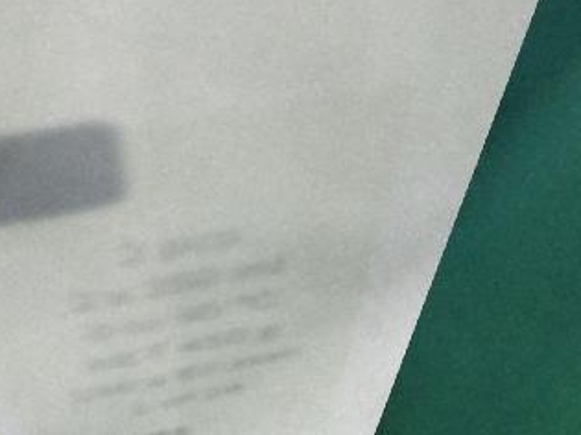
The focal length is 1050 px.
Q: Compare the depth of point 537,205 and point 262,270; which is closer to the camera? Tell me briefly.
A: Looks like point 262,270.
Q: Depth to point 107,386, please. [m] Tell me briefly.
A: About 0.182 metres from the camera.
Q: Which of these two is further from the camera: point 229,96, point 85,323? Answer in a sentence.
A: Point 85,323 is further.
